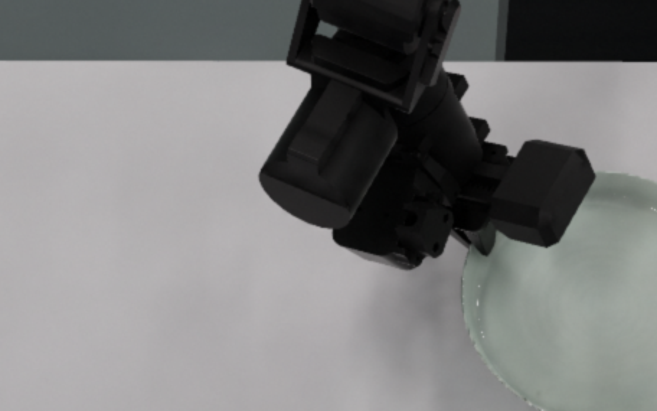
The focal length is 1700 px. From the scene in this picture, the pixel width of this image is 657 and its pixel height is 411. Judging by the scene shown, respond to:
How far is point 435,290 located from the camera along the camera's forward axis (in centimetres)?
114.9

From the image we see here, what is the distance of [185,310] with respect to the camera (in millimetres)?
1151

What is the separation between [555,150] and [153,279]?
0.310 metres

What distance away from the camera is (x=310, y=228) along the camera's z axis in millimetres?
1178

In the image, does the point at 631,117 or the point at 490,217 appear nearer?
the point at 490,217

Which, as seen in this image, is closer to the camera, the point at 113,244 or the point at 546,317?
the point at 546,317

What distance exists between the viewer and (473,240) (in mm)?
1088

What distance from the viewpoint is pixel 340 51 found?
3.068 ft

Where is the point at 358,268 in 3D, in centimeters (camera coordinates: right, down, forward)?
(2.0, 4.3, 116.0)

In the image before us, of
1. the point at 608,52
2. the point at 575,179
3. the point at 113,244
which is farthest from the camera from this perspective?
the point at 608,52

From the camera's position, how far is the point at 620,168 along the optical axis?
1190mm

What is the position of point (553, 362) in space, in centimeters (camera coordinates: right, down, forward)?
(14.3, 9.9, 107.5)

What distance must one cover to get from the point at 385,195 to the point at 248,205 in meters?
0.206

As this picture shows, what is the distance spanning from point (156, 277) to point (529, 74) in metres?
0.308

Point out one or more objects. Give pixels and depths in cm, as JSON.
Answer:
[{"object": "green plate", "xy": [630, 284], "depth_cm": 110.0}]

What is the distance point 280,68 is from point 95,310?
229 mm

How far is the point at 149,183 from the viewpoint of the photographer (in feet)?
3.944

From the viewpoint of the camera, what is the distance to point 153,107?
1234 millimetres
